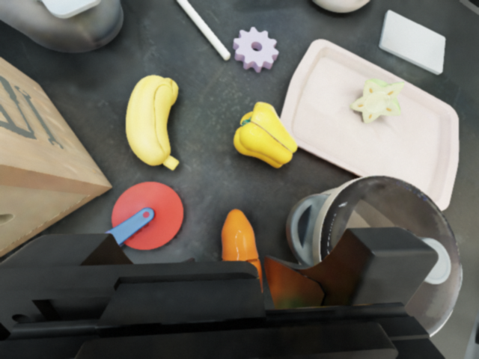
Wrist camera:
lens-to-toy pizza cutter at [153, 226] distance (centimetres): 15.2
the toy bell pepper at [252, 143] offset from gripper (L/R) (centimetres; use signs: + is right): 2.1
the purple toy gear at [241, 54] side relative to gripper (left/right): right
the starfruit at [372, 105] from fingertips, gripper axes (centimetres; use signs: + is right and down and forward): 16.4, -12.2, 9.5
end effector advance needed to reach the white board at [406, 31] (centimetres): 19.4
three-part fingertip move to the toy banana at [144, 98] (centimetres; count right and down and forward as positive): -6.8, -12.9, 5.7
the toy pizza cutter at [153, 226] lateral offset from jaws (centimetres; positive means right): -6.7
